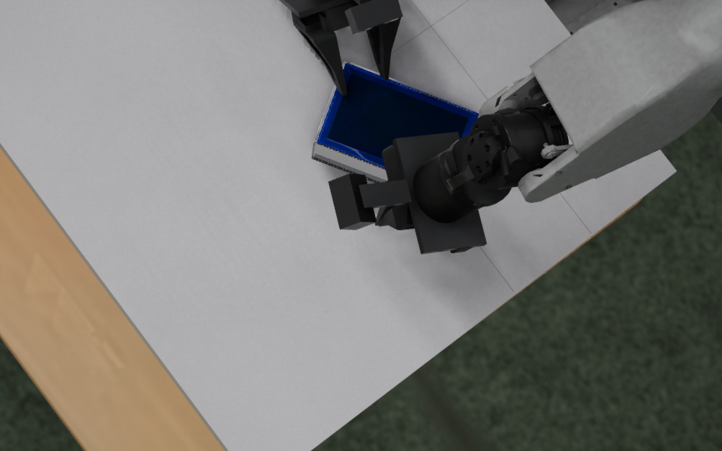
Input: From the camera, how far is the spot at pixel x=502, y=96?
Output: Depth: 1.94 metres.
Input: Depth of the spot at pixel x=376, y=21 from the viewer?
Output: The depth is 2.06 metres.
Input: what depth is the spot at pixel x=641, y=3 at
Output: Around 1.90 metres.
